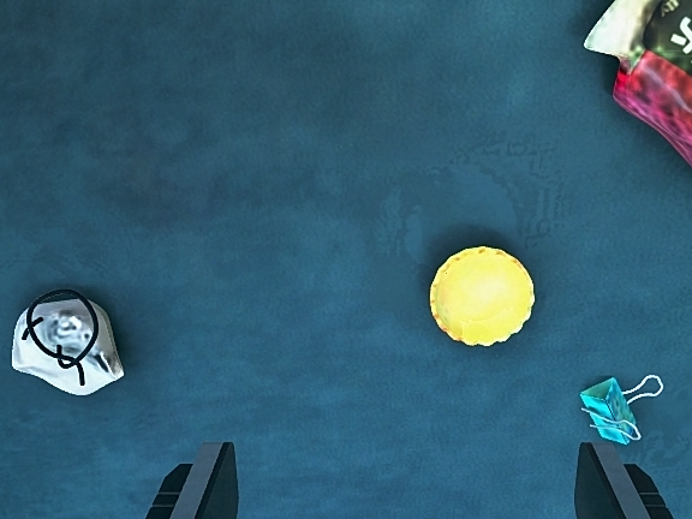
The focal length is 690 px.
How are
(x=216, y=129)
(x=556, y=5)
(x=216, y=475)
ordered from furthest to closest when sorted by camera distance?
(x=216, y=129) > (x=556, y=5) > (x=216, y=475)

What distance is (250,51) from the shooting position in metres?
0.290

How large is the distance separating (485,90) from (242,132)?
106 mm

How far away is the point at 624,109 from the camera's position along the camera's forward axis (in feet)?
0.948

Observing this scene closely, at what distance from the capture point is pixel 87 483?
0.367 metres

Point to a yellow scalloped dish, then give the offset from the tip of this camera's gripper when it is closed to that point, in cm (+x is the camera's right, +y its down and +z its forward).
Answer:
[484, 309], offset (4.9, -2.8, 13.9)

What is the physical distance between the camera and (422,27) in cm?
28.2

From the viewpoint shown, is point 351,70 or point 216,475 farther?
point 351,70

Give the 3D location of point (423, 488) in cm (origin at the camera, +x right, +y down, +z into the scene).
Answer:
(4.0, 11.9, 35.9)

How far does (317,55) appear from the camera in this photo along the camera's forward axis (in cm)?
28.9

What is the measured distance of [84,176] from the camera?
311mm

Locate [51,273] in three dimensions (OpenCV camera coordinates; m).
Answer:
(-0.135, 0.006, 0.328)

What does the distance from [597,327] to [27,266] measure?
10.52 inches

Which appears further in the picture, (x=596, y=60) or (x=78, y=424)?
(x=78, y=424)

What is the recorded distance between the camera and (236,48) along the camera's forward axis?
0.950ft

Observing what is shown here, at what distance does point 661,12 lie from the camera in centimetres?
25.4

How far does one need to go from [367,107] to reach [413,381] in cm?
13.4

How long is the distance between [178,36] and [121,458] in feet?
0.691

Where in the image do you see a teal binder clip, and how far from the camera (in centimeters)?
[603,400], 32.0 centimeters

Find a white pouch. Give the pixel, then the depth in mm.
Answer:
[55,332], 308 mm
